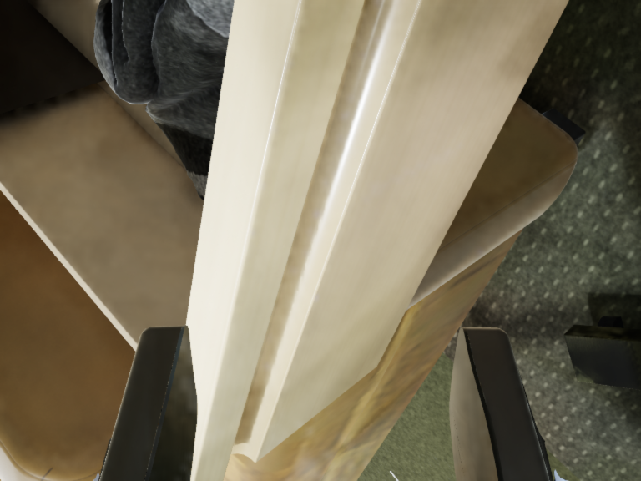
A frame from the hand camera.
| distance from fingertips to the spot at pixel 294,298 | 0.144 m |
| the spot at pixel 376,228 side-to-side offset relative to the gripper | 0.019 m to the right |
| forward gap from the fingertips along the approach axis to the spot at pixel 376,228 | 0.125 m |
| Euclidean distance to the spot at pixel 117,212 from fingertips | 0.303 m |
